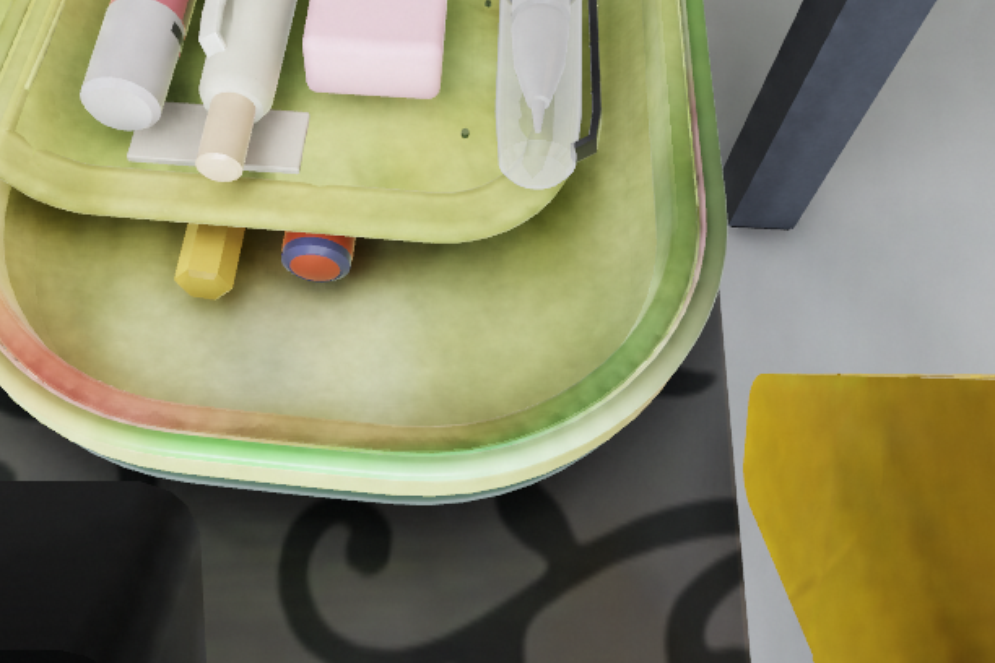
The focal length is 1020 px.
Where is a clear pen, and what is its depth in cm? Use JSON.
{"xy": [553, 90], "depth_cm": 13.6}
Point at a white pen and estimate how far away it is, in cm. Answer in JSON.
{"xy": [262, 2], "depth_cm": 14.6}
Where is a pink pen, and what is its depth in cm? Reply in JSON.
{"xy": [132, 85], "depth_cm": 13.8}
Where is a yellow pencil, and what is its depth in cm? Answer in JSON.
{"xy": [199, 268], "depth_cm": 14.0}
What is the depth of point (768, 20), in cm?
77.1
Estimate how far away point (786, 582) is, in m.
0.11
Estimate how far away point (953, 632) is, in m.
0.08
